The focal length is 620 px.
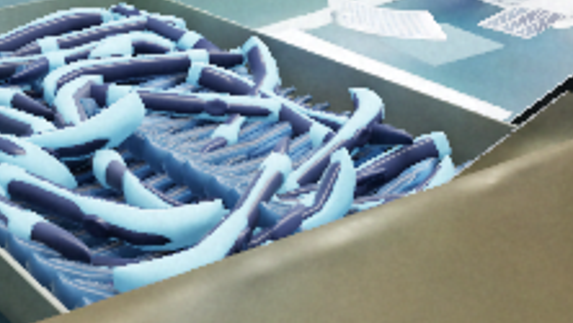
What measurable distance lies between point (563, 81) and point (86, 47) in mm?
534

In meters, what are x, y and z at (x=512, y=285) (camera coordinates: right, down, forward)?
(0.103, 0.056, 0.281)

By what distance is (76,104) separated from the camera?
520 mm

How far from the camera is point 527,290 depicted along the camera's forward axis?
0.278m

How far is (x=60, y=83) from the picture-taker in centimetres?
56.0

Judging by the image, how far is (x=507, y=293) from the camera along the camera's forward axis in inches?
10.88

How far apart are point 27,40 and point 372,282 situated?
0.528m

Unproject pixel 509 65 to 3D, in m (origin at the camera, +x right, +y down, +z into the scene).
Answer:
(0.277, -0.119, 0.759)

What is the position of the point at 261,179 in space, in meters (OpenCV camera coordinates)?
(-0.016, 0.012, 0.432)

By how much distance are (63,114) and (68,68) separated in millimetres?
86

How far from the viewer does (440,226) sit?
31.8cm

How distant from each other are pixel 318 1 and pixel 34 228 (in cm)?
68.7

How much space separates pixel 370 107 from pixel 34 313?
11.77 inches

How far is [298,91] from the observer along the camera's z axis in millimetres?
640

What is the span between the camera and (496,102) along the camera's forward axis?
0.666m

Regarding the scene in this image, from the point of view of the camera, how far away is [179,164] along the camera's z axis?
45.7 cm

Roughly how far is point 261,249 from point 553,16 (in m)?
0.800

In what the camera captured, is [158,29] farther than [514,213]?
Yes

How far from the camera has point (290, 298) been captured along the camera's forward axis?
0.271 m
